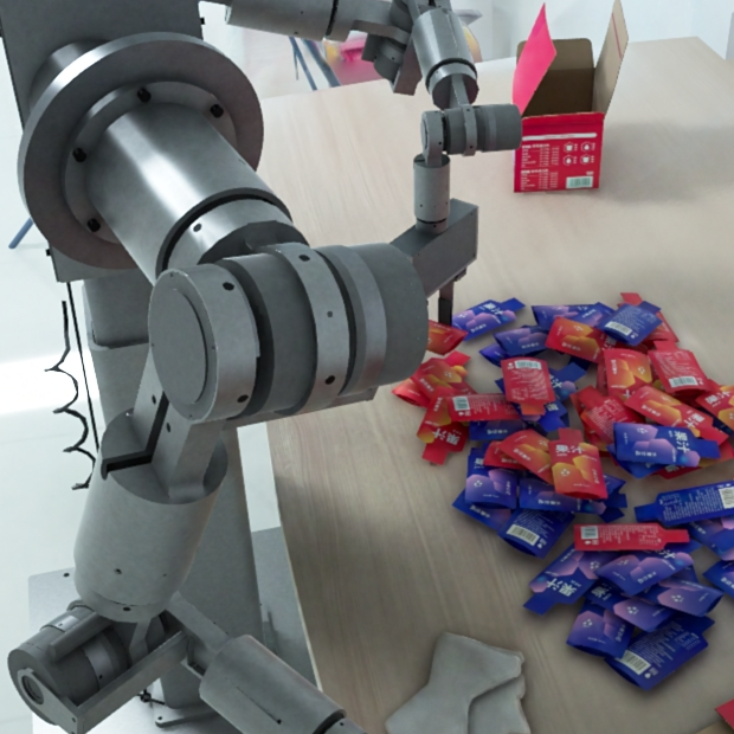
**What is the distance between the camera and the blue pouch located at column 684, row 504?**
1.6m

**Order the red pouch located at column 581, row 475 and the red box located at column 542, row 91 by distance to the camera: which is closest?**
the red pouch

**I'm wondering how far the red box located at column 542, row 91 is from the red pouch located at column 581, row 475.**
1.0m

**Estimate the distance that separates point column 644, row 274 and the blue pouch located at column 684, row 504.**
0.6m

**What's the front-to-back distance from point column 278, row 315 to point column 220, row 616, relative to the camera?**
0.8m

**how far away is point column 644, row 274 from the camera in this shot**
2.0m

